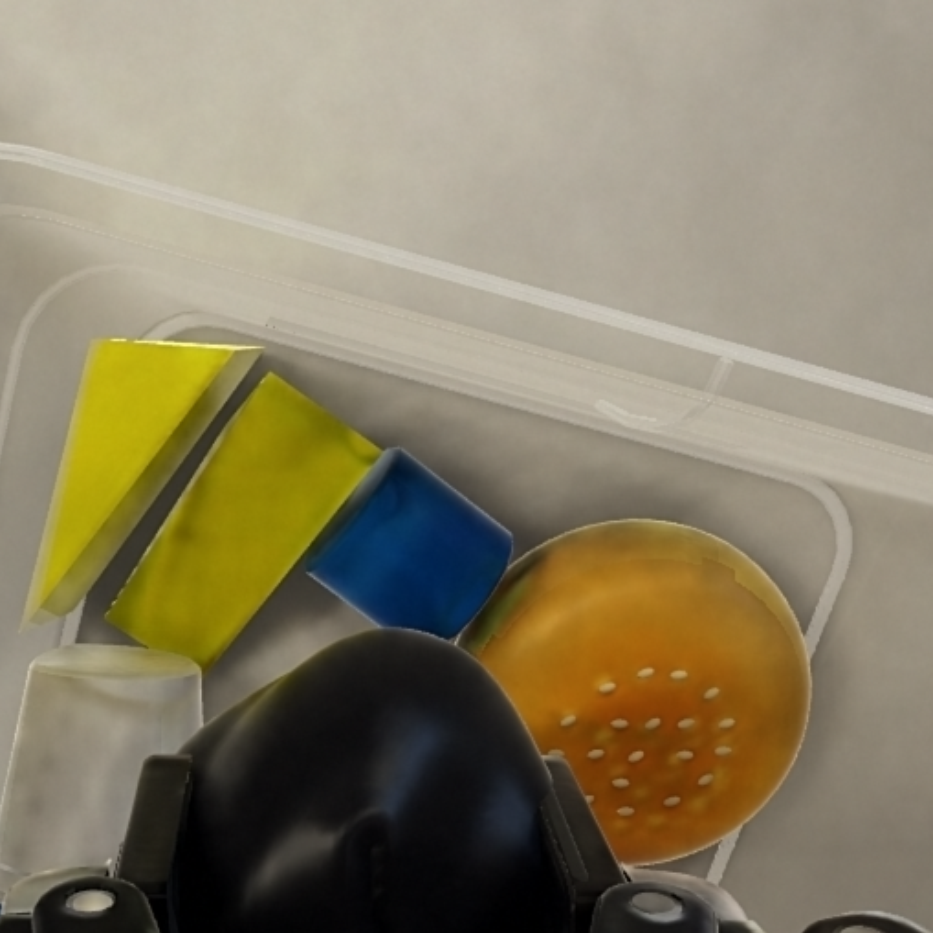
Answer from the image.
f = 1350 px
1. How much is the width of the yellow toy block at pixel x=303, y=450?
It measures about 2.5 cm.
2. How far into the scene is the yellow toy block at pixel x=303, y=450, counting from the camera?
Looks like 24.0 cm.
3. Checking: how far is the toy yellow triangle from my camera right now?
The depth is 23.9 cm.
